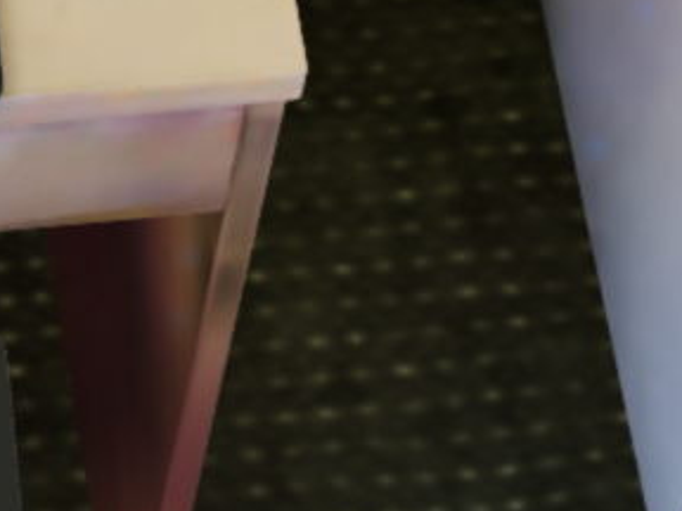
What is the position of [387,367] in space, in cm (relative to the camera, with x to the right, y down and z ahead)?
(2.9, 7.0, 273.2)

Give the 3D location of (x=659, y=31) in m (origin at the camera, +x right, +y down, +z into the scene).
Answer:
(0.187, -0.131, 2.579)

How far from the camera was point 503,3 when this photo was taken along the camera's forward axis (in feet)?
9.420

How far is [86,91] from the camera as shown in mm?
1947

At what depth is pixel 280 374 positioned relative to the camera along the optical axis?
2720mm

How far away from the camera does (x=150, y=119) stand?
1.989m

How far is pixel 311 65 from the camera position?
2.830m

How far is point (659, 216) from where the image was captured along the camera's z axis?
2616 mm

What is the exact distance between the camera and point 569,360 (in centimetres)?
275.1

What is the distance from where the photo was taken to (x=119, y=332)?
2468mm

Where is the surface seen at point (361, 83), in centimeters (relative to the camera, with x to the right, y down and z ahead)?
(1.3, -11.1, 282.8)

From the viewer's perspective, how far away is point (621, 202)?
2.705 m
